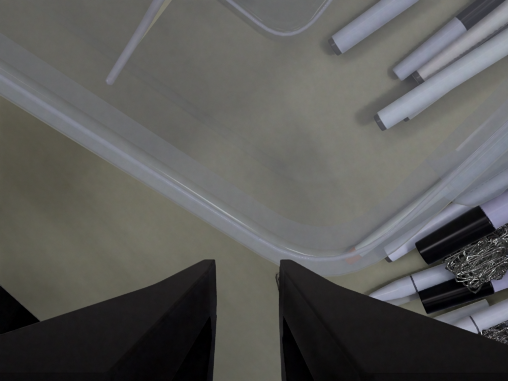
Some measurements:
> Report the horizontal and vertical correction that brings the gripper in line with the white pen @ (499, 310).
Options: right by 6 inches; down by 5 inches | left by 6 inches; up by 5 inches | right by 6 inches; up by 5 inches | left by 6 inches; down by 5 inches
right by 6 inches; down by 5 inches
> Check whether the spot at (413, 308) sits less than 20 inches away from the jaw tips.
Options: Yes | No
Yes
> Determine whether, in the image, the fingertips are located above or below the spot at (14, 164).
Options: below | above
below
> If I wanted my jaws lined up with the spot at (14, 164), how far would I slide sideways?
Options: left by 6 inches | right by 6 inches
left by 6 inches
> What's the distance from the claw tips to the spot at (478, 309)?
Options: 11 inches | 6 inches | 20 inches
11 inches
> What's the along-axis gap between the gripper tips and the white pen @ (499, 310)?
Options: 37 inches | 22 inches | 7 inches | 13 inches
7 inches
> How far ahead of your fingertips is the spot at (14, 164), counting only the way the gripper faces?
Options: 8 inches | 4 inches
8 inches
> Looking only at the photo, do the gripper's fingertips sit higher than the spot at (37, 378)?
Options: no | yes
yes
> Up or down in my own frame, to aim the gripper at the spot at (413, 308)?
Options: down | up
down
